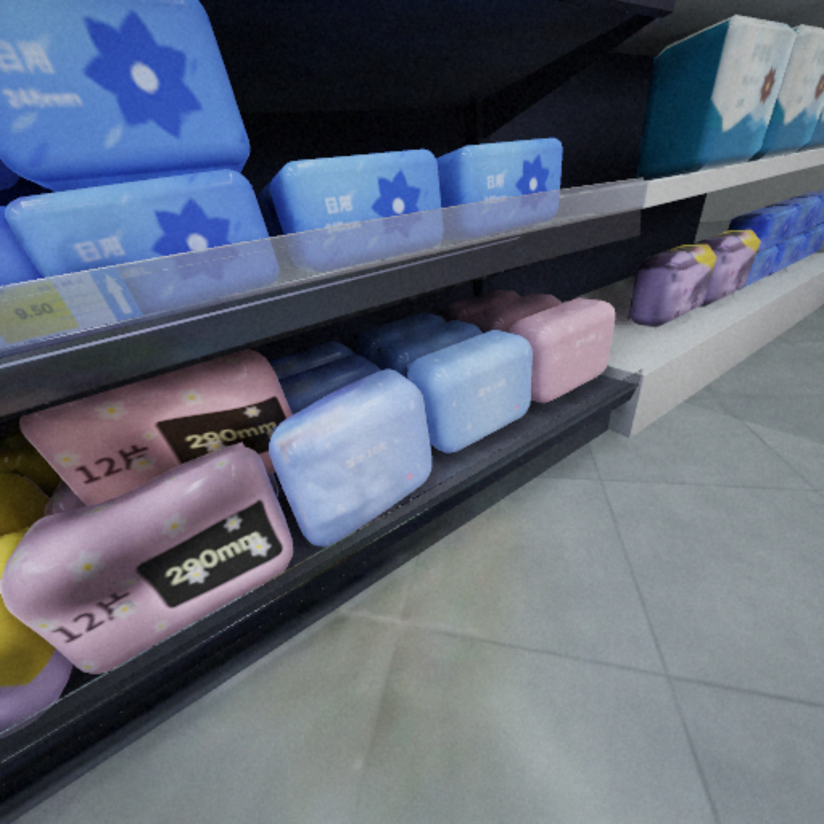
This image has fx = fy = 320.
[INFO] the blue pack at (390, 190) longest dimension: 0.174 m
[INFO] the blue pack at (390, 190) depth from viewpoint: 0.327 m
